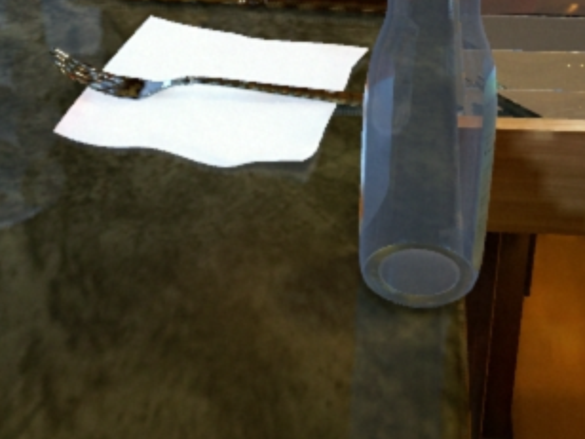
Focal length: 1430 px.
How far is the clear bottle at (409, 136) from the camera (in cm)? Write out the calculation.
Actual size ≈ 5.7 cm
Opposite edges: (363, 134), (493, 142)
Apparent size = √((493 − 363)² + (142 − 134)²) = 130 px
Distance = focal length × actual size ÷ apparent size = 1430 × 5.7 ÷ 130 = 62.7 cm
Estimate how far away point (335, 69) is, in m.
0.871
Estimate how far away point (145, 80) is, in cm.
84.5
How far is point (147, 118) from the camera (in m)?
0.812
